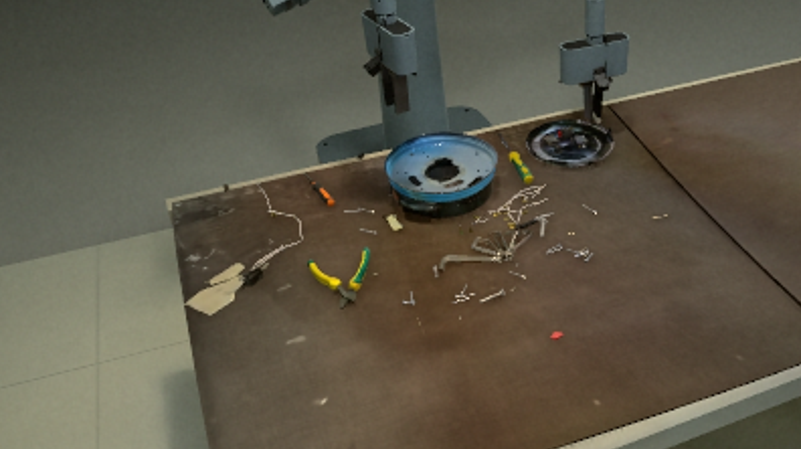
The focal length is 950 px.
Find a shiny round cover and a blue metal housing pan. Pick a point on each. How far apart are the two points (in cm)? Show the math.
Shiny round cover: pixel (595, 146), depth ≈ 216.2 cm
Blue metal housing pan: pixel (437, 146), depth ≈ 211.1 cm
Offset across the image ≈ 35.7 cm
Depth offset = 216.2 − 211.1 = 5.1 cm
Distance = √(offset across the image² + depth offset²) = √(35.7² + 5.1²) = 36.1 cm
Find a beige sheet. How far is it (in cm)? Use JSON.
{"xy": [215, 300], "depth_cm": 177.4}
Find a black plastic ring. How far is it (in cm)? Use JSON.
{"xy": [403, 201], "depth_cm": 195.5}
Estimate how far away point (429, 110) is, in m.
2.44
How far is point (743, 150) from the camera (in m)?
2.12
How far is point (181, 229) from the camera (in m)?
1.98
